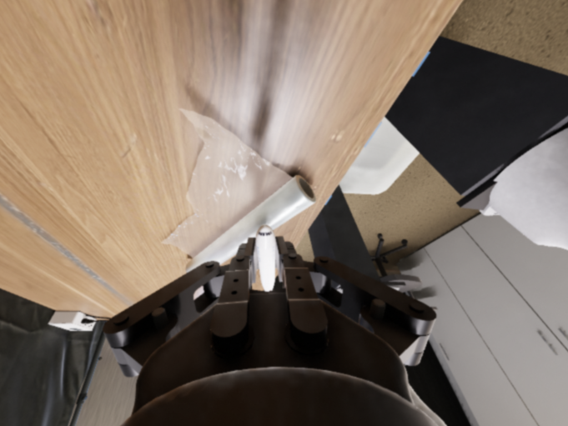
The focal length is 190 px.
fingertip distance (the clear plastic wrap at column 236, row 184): 5.5 inches
